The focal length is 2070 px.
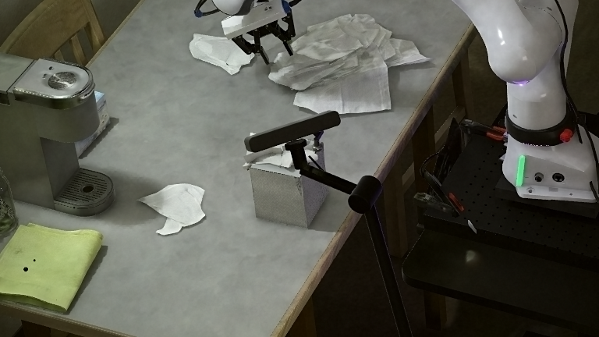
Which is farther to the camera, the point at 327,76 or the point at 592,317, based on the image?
the point at 327,76

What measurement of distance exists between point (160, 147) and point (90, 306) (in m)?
0.475

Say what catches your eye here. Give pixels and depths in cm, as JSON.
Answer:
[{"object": "crumpled tissue", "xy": [290, 68], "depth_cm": 440.8}, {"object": "yellow-green folded cloth", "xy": [54, 278], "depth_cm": 395.5}, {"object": "crumpled white tissues", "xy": [342, 45], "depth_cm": 442.5}]

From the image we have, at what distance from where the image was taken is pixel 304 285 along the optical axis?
3913 millimetres

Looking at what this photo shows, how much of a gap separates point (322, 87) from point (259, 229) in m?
0.435

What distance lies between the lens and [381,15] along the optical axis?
4.549 m

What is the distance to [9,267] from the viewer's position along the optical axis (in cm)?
399.4

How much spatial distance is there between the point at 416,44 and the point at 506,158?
531mm

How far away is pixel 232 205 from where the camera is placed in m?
4.109

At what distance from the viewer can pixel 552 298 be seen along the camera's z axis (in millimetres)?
3872

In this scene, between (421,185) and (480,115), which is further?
(480,115)

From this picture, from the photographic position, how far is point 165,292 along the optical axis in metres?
3.934

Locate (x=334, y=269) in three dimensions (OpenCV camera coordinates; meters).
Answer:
(0.085, 0.247, 5.049)

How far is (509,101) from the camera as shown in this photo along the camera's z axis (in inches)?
153.82

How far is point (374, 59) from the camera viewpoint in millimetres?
4373

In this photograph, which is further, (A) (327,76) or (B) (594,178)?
(A) (327,76)

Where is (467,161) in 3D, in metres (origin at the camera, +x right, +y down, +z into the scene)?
(0.337, -0.013, 4.138)

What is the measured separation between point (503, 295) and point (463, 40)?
30.00 inches
